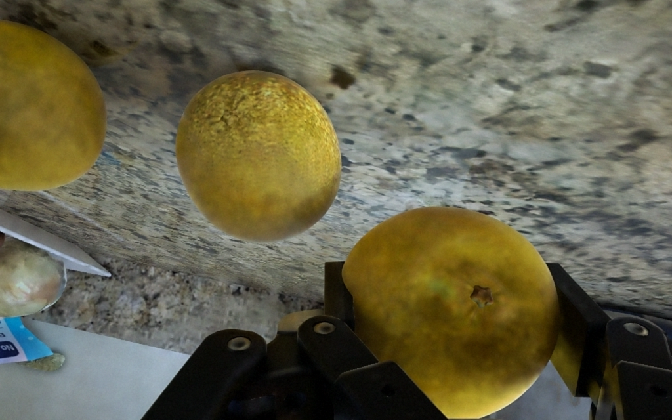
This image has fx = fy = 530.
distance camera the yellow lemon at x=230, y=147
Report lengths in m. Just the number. 0.151
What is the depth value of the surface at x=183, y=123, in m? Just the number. 0.160
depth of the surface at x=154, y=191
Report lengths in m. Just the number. 0.354
